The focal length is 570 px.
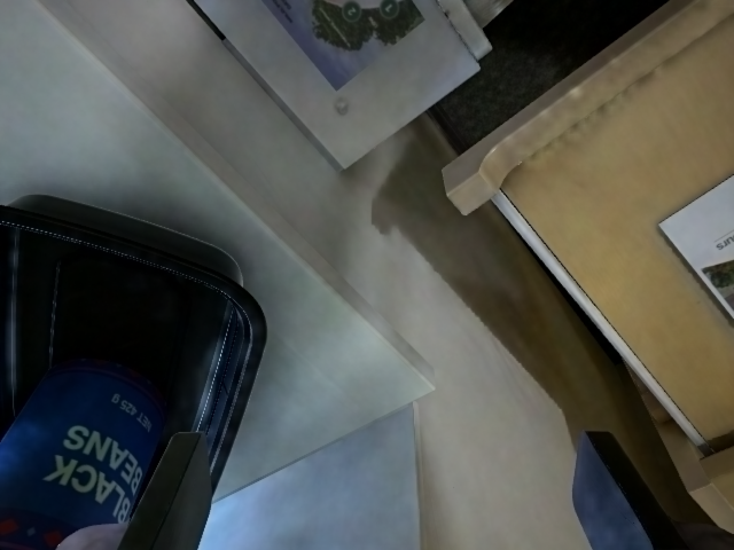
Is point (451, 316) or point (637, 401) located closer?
point (451, 316)

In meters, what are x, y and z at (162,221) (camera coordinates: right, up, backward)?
(-0.097, 0.025, -0.271)

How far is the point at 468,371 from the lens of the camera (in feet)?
1.484

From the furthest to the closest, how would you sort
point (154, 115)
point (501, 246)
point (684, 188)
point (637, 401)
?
point (637, 401)
point (501, 246)
point (684, 188)
point (154, 115)

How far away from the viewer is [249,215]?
0.268 metres

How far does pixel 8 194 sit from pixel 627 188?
33.2 cm

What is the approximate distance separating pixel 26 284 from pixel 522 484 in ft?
1.147

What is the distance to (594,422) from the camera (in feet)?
2.469

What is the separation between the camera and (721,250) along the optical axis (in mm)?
363

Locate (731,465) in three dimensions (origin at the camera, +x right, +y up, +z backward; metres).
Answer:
(0.281, -0.147, -0.443)

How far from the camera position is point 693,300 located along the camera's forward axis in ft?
1.286

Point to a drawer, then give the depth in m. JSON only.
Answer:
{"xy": [603, 167], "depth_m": 0.337}

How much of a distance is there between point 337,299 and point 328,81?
180mm

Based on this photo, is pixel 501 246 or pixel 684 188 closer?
pixel 684 188

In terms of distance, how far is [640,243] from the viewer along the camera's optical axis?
36.6 cm

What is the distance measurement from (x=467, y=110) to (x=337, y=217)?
706 millimetres

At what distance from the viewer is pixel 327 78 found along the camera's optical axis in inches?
15.66

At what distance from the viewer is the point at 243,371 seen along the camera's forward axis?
0.267 meters
